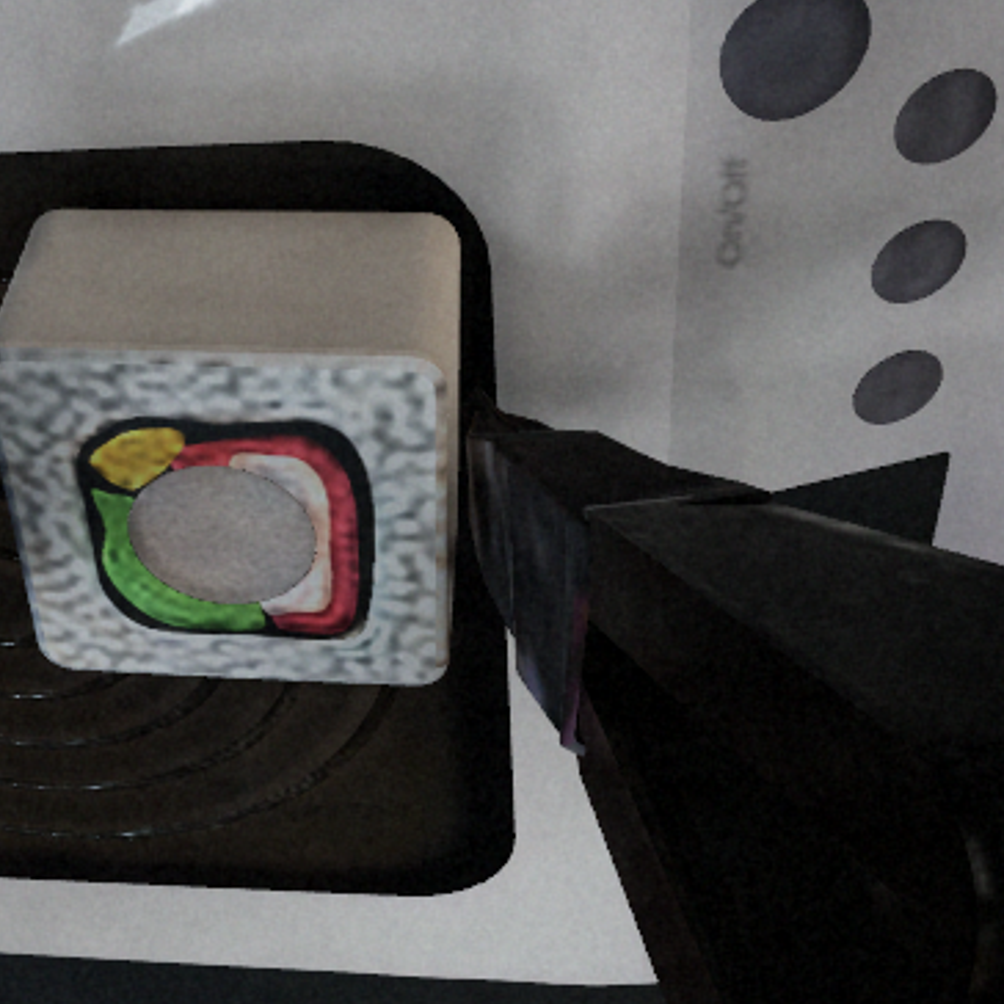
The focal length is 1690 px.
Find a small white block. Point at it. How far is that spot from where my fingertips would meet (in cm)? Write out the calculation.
Where the fingertips would meet: at (237, 468), depth ≈ 15.1 cm
Small white block: at (153, 475), depth ≈ 13.8 cm
Forward = object depth - fingertip depth = 13.8 - 15.1 = -1.3 cm
Right of the fingertips ≈ -0.7 cm
Down from the fingertips ≈ 0.1 cm
Straight-line distance = √(forward² + right² + down²) = √((-1.3)² + (-0.7)² + 0.1²) = 1.5 cm
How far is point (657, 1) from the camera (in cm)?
12.9
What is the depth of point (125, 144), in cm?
14.5
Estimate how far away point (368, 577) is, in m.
0.14
